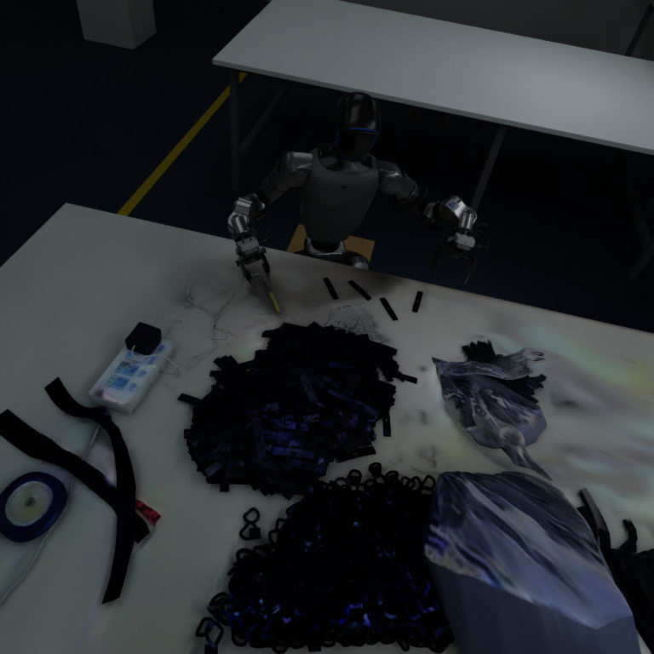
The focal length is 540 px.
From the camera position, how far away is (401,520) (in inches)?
42.50

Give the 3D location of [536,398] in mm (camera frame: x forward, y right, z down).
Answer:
(1408, 547, 188)

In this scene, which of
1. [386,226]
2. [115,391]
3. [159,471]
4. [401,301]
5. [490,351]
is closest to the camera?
[159,471]

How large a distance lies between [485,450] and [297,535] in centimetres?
50.2

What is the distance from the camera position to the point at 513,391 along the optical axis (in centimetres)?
137.8

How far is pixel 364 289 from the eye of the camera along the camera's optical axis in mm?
1625

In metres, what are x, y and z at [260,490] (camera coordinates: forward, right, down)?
(1.151, -0.142, 0.348)

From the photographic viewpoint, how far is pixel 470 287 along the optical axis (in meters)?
2.871

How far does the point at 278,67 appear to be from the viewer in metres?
2.658

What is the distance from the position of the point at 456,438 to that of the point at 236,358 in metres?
0.585

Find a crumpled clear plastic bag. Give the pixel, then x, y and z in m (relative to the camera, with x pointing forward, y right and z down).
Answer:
(495, 414), at (1.291, 0.402, 0.209)

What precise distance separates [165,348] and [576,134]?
217.3 centimetres

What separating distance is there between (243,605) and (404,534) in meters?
0.334

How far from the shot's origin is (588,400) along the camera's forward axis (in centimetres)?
142.3

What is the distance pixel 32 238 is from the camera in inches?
63.68

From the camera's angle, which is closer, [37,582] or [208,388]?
[37,582]

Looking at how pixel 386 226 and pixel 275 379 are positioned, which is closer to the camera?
pixel 275 379

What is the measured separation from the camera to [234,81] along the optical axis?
2770 mm
